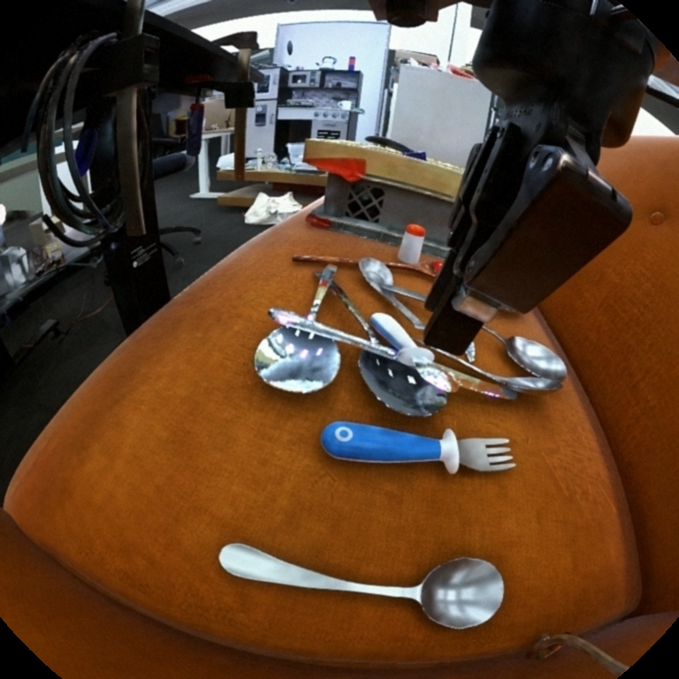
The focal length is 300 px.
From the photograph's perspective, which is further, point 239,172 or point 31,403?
point 31,403

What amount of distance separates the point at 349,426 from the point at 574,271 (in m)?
0.143

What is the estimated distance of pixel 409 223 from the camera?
48.3 cm

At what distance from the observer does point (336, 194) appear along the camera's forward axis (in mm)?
483

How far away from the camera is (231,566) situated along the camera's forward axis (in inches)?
4.36

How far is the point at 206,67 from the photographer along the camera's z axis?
287 mm

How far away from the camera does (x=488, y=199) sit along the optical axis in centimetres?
9.5

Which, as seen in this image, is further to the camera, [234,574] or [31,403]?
[31,403]

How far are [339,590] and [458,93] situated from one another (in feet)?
5.626

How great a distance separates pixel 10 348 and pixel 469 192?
5.085 feet

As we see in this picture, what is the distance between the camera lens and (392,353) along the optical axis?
0.770 feet

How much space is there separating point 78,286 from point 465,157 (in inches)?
81.81

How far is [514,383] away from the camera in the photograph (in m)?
0.251

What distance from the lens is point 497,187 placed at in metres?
0.092

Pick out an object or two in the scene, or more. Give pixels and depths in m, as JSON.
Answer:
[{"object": "silver serving spoon", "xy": [543, 360], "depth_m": 0.283}, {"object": "fork", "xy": [393, 446], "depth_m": 0.169}, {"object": "table knife", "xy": [283, 314], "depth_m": 0.245}]

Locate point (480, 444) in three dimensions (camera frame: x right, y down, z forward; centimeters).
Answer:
(9.9, 7.4, 18.8)

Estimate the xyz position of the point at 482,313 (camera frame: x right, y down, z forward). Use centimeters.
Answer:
(5.8, -1.1, 11.4)

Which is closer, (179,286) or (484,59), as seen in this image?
(484,59)
